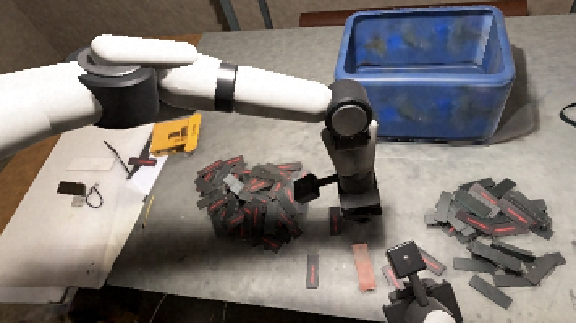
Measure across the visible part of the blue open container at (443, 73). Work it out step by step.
Real size ≈ 31.7 cm
Endpoints: (333, 73), (515, 73)
Size in pixels = 515 - 333 = 182 px
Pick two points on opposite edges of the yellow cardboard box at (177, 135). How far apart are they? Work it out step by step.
Real size ≈ 12.2 cm
Endpoints: (150, 143), (198, 130)
Size in pixels = sqrt((198 - 150)^2 + (143 - 130)^2) = 50 px
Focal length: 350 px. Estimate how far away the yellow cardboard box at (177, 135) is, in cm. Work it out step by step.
Depth = focal length * real size / size in pixels = 350 * 12.2 / 50 = 85.4 cm
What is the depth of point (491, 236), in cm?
62.6
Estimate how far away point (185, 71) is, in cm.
41.0
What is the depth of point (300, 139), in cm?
84.2
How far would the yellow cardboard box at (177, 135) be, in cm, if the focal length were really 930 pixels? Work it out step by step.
Depth = focal length * real size / size in pixels = 930 * 12.2 / 50 = 226.9 cm
